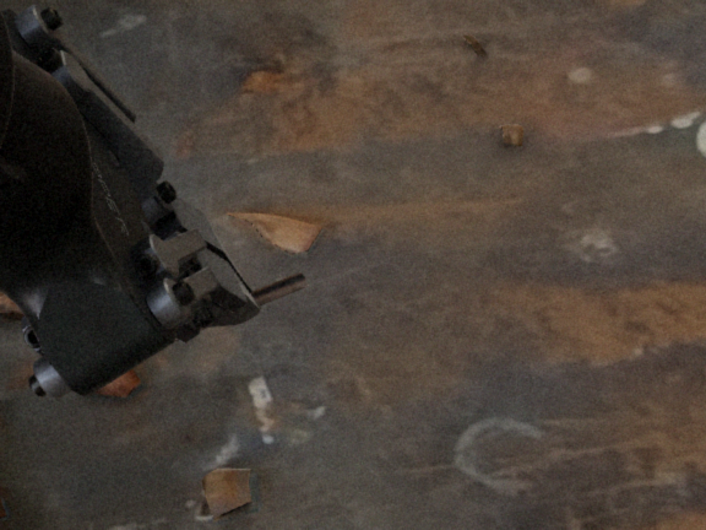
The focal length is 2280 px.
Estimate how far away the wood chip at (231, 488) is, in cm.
62.2
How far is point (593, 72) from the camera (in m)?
0.759
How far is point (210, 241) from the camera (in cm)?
58.5
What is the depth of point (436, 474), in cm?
63.7
